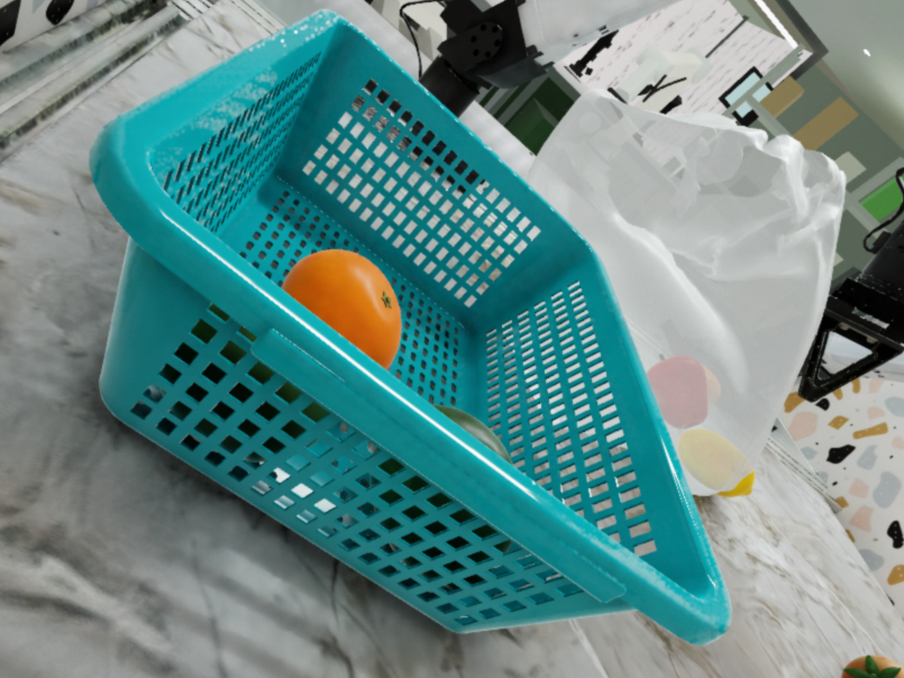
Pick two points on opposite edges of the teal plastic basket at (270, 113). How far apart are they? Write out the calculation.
Actual size: about 23.4 cm
Opposite edges: (121, 114), (694, 644)
Size in pixels = sqrt((694 - 121)^2 + (644 - 114)^2) = 781 px
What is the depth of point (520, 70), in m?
0.673
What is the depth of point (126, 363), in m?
0.216
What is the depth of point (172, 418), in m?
0.228
